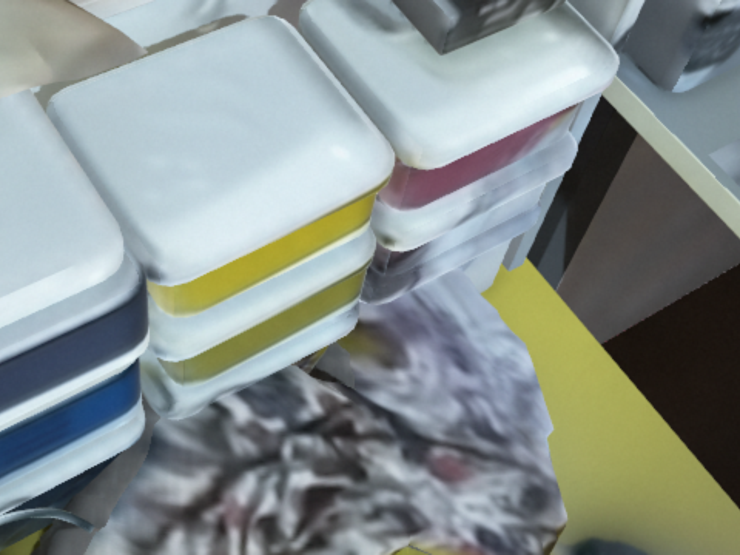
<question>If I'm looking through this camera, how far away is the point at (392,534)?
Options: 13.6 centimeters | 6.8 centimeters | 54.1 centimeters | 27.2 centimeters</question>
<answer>54.1 centimeters</answer>
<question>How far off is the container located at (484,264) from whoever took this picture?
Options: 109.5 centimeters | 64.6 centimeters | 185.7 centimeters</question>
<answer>64.6 centimeters</answer>
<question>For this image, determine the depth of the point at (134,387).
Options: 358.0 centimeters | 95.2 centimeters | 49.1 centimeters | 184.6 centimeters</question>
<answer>49.1 centimeters</answer>
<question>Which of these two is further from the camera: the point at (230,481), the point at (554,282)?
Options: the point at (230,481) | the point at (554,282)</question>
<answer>the point at (554,282)</answer>
